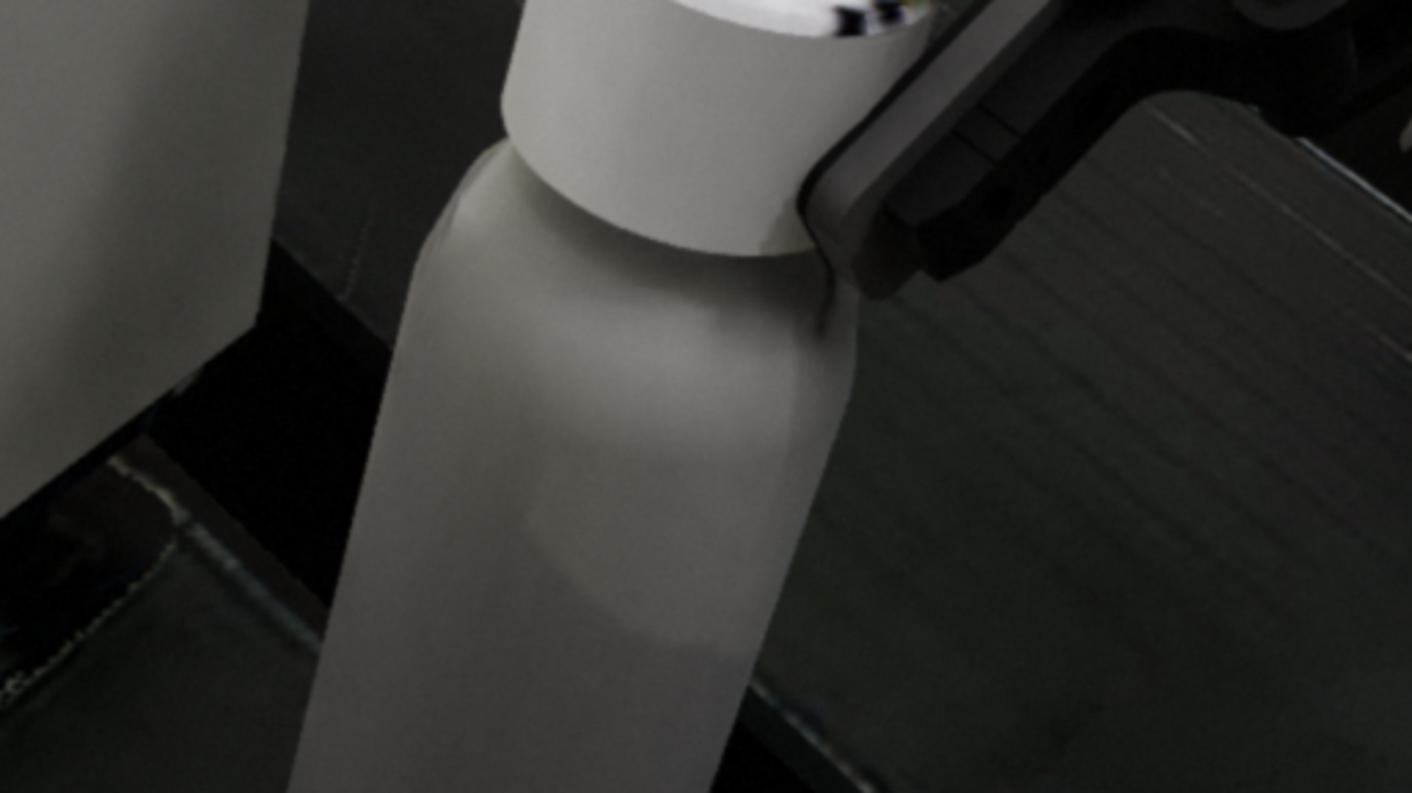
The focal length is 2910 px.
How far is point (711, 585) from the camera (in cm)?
34.1
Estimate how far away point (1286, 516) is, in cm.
62.0
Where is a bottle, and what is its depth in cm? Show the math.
Pixel: (639, 342)
Edges: (399, 335), (818, 484)
Apparent size = √((818 − 399)² + (484 − 335)²) = 445 px
Physical size ≈ 5.2 cm
Depth = focal length × physical size ÷ apparent size = 2910 × 5.2 ÷ 445 = 34.0 cm
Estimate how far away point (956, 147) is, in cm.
31.3
